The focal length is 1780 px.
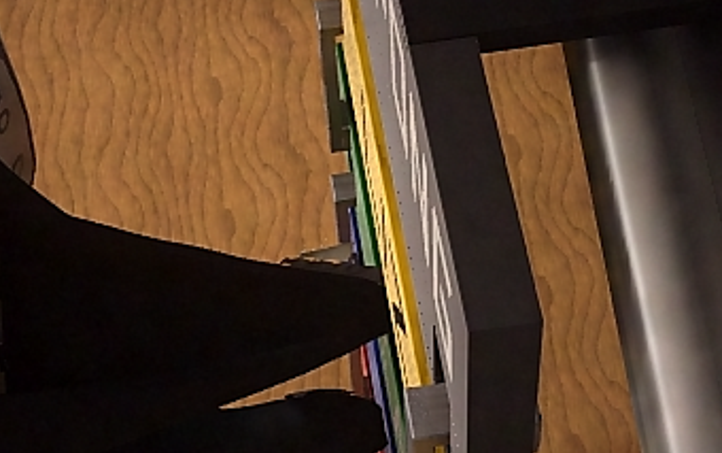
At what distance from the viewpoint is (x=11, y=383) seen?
315 mm

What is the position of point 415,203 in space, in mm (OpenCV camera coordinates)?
(7, -3, 231)

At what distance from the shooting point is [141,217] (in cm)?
64.8

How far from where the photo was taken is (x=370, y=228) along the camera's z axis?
356 mm

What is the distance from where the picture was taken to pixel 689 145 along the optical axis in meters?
0.215

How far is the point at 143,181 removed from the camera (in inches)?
25.89

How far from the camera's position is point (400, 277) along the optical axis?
0.281m

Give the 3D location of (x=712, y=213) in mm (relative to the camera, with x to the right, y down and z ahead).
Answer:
(41, -1, 211)

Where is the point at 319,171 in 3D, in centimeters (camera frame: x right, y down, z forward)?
(-1.5, -2.0, 65.7)

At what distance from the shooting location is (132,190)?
0.656m

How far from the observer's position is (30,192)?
1.052ft

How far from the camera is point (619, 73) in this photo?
213 mm

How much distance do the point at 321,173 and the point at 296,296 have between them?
1.067ft
